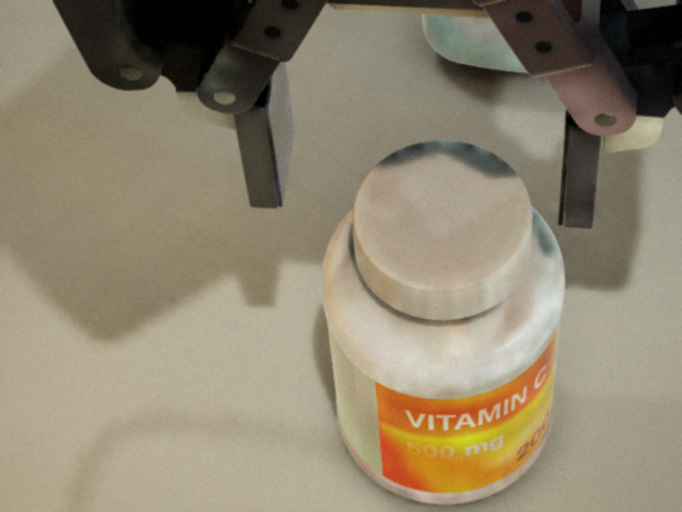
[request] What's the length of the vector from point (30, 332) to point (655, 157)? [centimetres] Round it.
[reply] 18
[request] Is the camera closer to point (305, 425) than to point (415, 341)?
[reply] no
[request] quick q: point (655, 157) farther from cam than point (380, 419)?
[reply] yes
